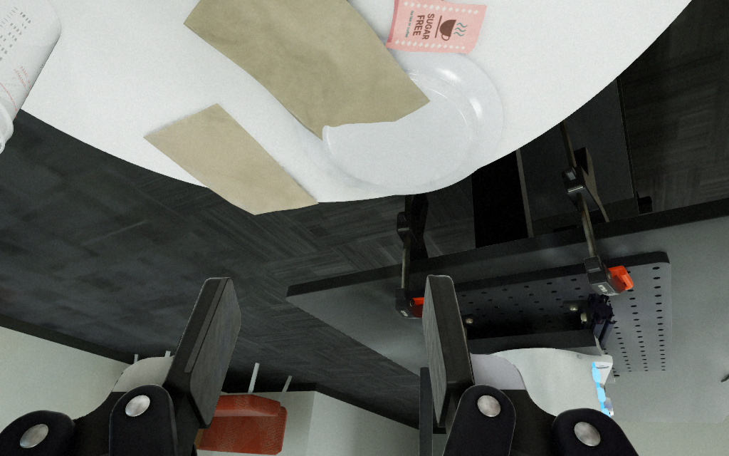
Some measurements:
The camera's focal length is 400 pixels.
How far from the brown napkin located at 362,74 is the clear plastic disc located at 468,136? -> Around 10.9 cm
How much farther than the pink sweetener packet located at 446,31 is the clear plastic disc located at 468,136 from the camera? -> Around 7.0 cm
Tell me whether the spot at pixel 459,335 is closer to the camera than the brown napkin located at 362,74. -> Yep
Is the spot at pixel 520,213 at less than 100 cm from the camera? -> Yep
